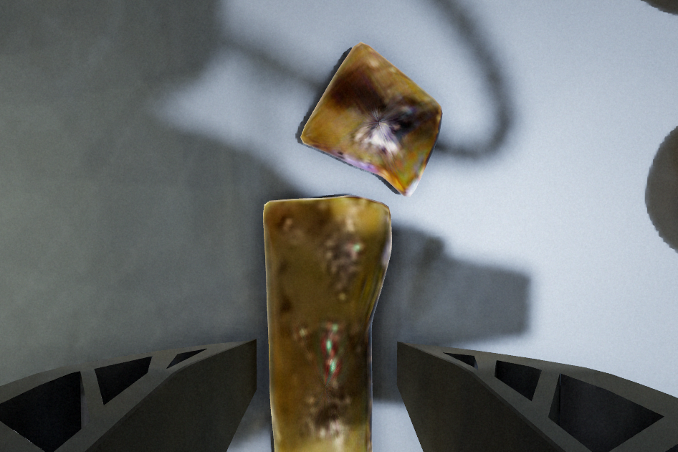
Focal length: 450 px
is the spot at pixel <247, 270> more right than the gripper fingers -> no
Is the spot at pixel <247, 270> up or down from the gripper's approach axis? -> up
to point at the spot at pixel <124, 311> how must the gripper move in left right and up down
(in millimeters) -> 48 mm to the left, then 17 mm up
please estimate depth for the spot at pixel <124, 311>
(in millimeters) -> 106 mm
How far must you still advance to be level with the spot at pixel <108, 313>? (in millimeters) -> 5 mm
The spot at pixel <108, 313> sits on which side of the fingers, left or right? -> left
